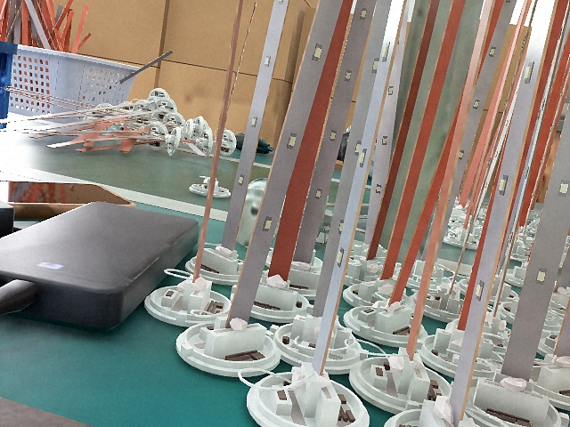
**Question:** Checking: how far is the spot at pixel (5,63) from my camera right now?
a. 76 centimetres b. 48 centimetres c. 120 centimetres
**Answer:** a. 76 centimetres

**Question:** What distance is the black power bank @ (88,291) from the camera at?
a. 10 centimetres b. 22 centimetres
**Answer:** b. 22 centimetres

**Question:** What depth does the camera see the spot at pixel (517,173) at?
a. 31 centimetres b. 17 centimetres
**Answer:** b. 17 centimetres

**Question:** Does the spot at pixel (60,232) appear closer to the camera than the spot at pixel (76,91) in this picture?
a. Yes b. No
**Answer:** a. Yes

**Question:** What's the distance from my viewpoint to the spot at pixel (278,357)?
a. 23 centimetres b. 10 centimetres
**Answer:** a. 23 centimetres

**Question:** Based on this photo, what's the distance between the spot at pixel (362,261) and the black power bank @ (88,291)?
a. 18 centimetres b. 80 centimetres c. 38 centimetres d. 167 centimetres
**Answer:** a. 18 centimetres

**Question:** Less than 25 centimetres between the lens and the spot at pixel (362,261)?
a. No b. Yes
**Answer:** a. No

